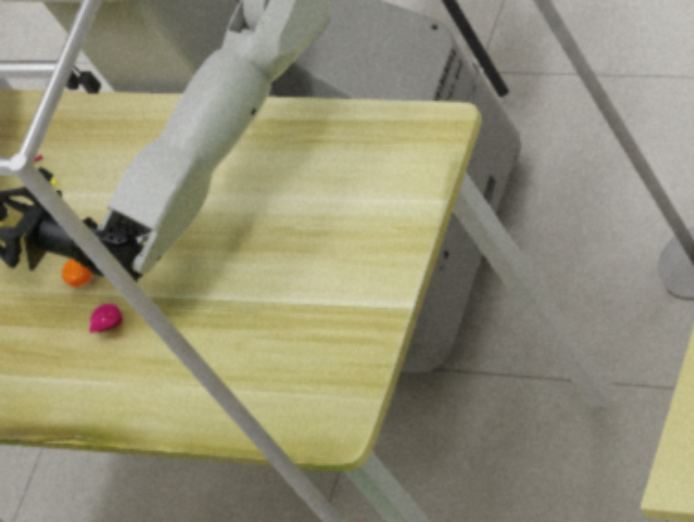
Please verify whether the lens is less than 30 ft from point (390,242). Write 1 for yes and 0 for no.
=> 1
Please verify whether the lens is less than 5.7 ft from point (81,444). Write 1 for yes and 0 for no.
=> 0
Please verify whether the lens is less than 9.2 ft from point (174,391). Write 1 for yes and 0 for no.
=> 0
